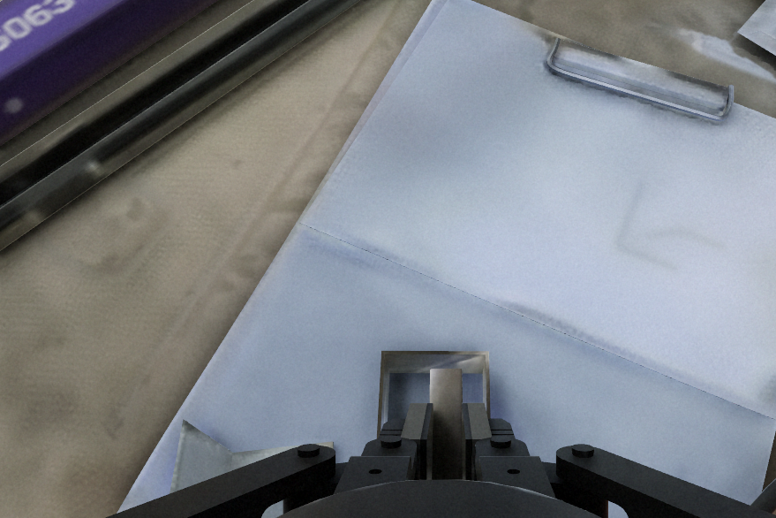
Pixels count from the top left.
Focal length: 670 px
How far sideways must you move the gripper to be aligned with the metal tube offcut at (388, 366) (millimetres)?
Left 23 mm

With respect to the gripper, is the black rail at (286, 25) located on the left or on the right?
Left

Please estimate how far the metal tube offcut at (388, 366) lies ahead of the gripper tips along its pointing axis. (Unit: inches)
2.8 in

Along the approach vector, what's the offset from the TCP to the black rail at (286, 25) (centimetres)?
17.2 cm

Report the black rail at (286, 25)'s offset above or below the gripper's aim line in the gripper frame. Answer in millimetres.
Up 172 mm

